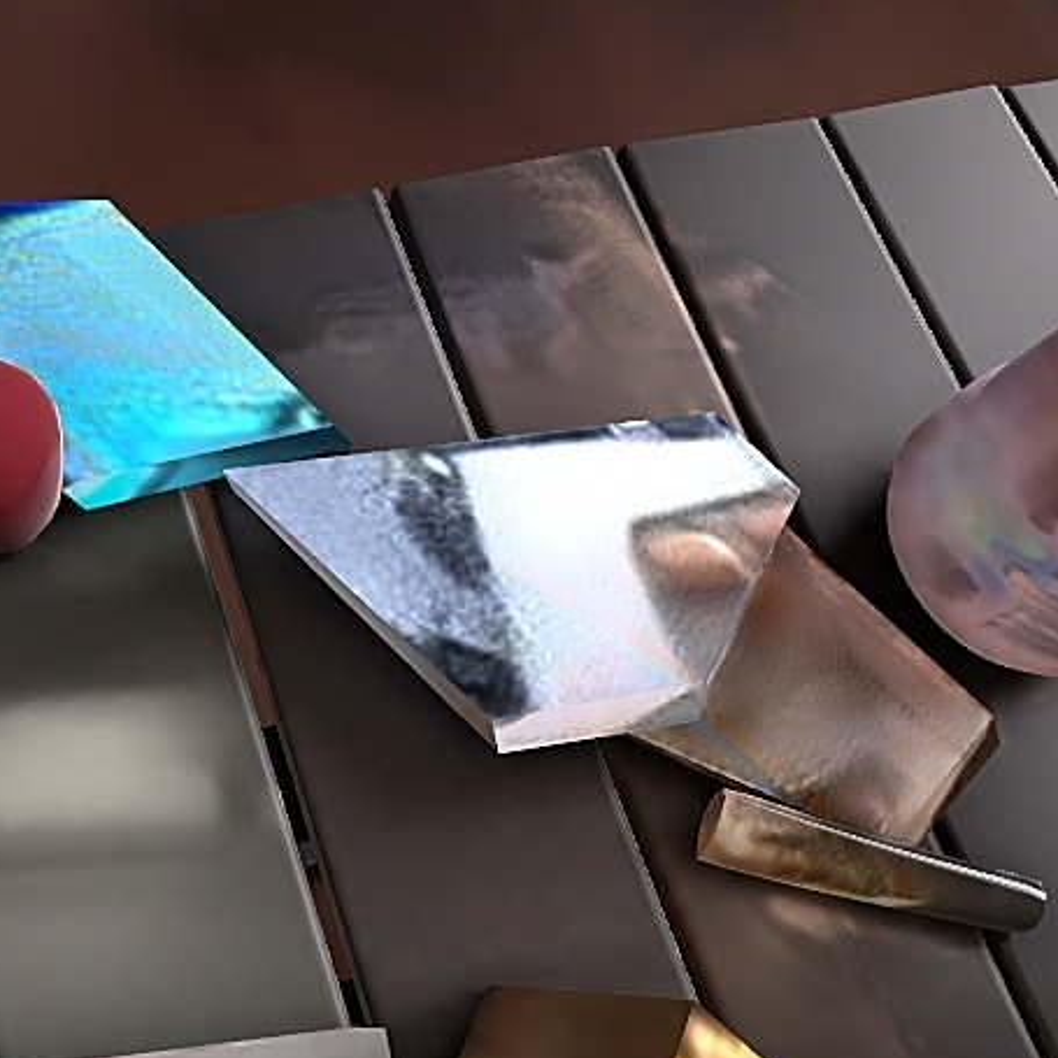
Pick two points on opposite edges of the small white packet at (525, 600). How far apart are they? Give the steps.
Actual size ≈ 5.7 cm
Edges: (506, 437), (542, 746)
Size in the image = √((542 − 506)² + (746 − 437)²) = 311 px
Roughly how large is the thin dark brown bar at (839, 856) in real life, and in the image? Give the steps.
Actual size ≈ 6.7 cm
Edges: (702, 822), (1043, 907)
Size in the image = √((1043 − 702)² + (907 − 822)²) = 351 px
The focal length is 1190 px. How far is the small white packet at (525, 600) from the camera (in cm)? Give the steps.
Depth = focal length × actual size ÷ size in the image = 1190 × 5.7 ÷ 311 = 21.8 cm
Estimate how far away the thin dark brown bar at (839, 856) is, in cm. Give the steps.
Depth = focal length × actual size ÷ size in the image = 1190 × 6.7 ÷ 351 = 22.7 cm
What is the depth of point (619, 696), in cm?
21.4
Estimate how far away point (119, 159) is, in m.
0.799
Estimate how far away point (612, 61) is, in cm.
92.4
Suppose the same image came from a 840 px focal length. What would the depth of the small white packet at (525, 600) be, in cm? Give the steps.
Depth = focal length × actual size ÷ size in the image = 840 × 5.7 ÷ 311 = 15.4 cm
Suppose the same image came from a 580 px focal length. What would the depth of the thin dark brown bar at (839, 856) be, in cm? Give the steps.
Depth = focal length × actual size ÷ size in the image = 580 × 6.7 ÷ 351 = 11.1 cm
